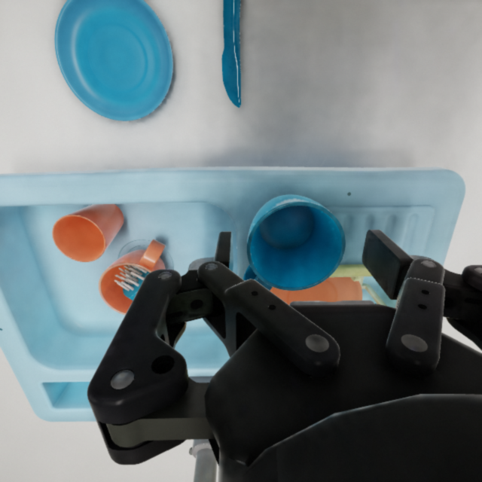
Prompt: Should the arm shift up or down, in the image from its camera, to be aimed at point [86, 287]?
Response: In the picture, down.

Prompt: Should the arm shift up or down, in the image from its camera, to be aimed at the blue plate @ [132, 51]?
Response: In the picture, up.

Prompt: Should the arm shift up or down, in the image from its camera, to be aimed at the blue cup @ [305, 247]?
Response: In the picture, down.

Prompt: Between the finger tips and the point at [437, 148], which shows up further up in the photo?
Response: The point at [437, 148] is further up in the photo.

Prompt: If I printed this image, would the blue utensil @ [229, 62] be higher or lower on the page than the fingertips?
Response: In the image, the blue utensil @ [229, 62] appears higher than the fingertips.

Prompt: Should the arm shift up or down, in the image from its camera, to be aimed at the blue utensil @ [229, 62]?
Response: In the picture, up.

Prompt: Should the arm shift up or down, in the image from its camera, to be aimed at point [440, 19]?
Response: In the picture, up.

